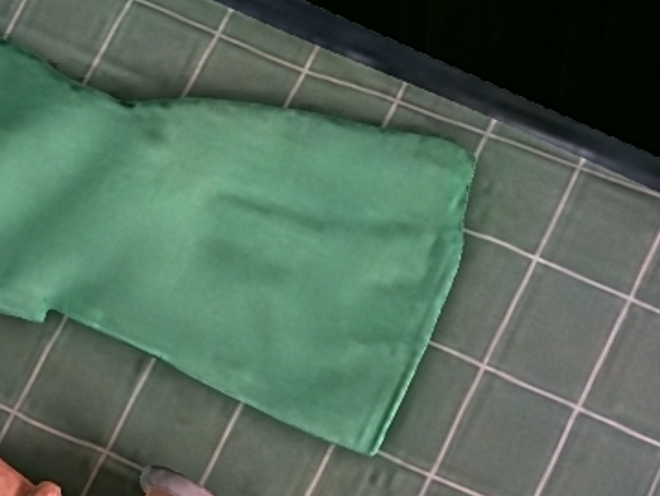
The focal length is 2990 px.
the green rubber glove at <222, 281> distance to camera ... 1165 millimeters
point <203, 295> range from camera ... 1163 millimeters
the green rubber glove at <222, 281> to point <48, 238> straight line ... 70 millimeters
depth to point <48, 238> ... 1168 millimeters
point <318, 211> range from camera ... 1176 millimeters
